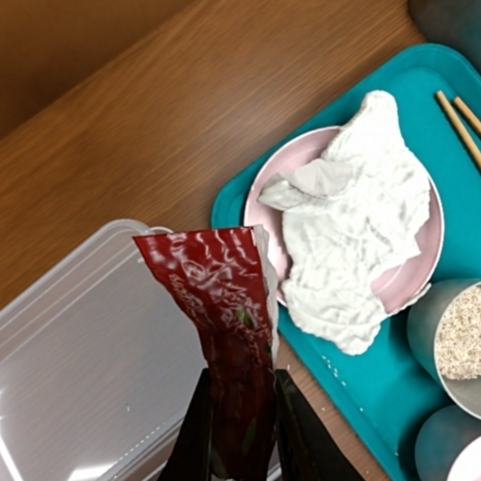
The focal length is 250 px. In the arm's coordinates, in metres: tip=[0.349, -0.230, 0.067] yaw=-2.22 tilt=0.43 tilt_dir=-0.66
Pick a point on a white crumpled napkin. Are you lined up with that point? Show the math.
White crumpled napkin: pixel (372, 177)
Where the gripper would land: (229, 321)
Error right in the picture ≈ 0.129 m
Error up in the picture ≈ 0.101 m
Picture right, in the arm's axes = (cos(yaw), sin(yaw)) = (cos(-2.22), sin(-2.22)) = (-0.605, -0.797)
Picture up, in the arm's axes = (-sin(yaw), cos(yaw)) = (0.797, -0.605)
Move = error right * picture right + error up * picture up = 0.129 * (-0.605, -0.797) + 0.101 * (0.797, -0.605) = (0.002, -0.164) m
Target = tip + move = (0.349, -0.230) + (0.002, -0.164) = (0.351, -0.394) m
Distance to move = sqrt(0.002^2 + (-0.164)^2) = 0.164 m
Lined up (within 0.02 m)? 0.164 >= 0.02, so no
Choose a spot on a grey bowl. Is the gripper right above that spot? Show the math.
Grey bowl: pixel (479, 402)
Where the gripper would land: (229, 321)
Error right in the picture ≈ 0.224 m
Error up in the picture ≈ -0.096 m
Picture right, in the arm's axes = (cos(yaw), sin(yaw)) = (cos(-2.22), sin(-2.22)) = (-0.605, -0.797)
Picture up, in the arm's axes = (-sin(yaw), cos(yaw)) = (0.797, -0.605)
Move = error right * picture right + error up * picture up = 0.224 * (-0.605, -0.797) + (-0.096) * (0.797, -0.605) = (-0.212, -0.120) m
Target = tip + move = (0.349, -0.230) + (-0.212, -0.120) = (0.137, -0.350) m
Distance to move = sqrt((-0.212)^2 + (-0.120)^2) = 0.244 m
Lined up (within 0.02 m)? 0.244 >= 0.02, so no
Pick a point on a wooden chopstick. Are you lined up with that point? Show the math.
Wooden chopstick: pixel (475, 120)
Where the gripper would land: (229, 321)
Error right in the picture ≈ 0.254 m
Error up in the picture ≈ 0.164 m
Picture right, in the arm's axes = (cos(yaw), sin(yaw)) = (cos(-2.22), sin(-2.22)) = (-0.605, -0.797)
Picture up, in the arm's axes = (-sin(yaw), cos(yaw)) = (0.797, -0.605)
Move = error right * picture right + error up * picture up = 0.254 * (-0.605, -0.797) + 0.164 * (0.797, -0.605) = (-0.023, -0.302) m
Target = tip + move = (0.349, -0.230) + (-0.023, -0.302) = (0.326, -0.532) m
Distance to move = sqrt((-0.023)^2 + (-0.302)^2) = 0.303 m
Lined up (within 0.02 m)? 0.303 >= 0.02, so no
